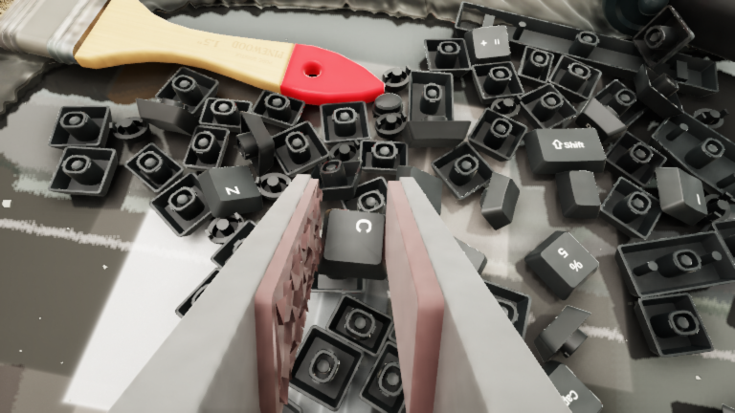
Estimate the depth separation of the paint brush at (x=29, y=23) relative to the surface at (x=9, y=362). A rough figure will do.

0.03 m.

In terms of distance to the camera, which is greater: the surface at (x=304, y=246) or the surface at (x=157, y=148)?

The surface at (x=157, y=148).

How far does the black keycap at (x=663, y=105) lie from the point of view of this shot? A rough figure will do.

0.15 m.

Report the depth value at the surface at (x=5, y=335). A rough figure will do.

0.12 m.

